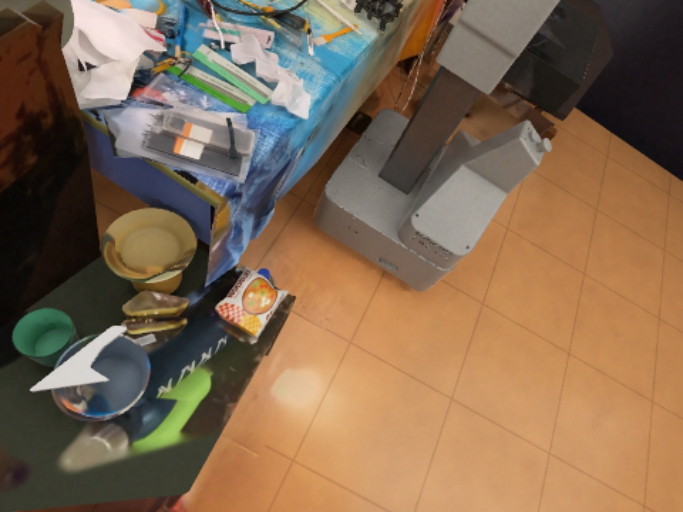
Question: Please tell me the depth of the yellow plate @ (157, 255) as seen from the camera. Measure in cm.
Answer: Approximately 86.2cm.

Question: Estimate the camera's range to the blue basin @ (104, 366). Measure in cm.
Answer: Approximately 88.3cm.

Question: How much farther from the camera is the point at (507, 222) than the crumpled white sheet @ (290, 91), in cm?
Answer: Approximately 103.0cm.

Question: What's the as-the-crow-flies distance from the yellow plate @ (157, 255) to the green tumbler @ (47, 326), in cm?
Answer: Approximately 24.0cm.

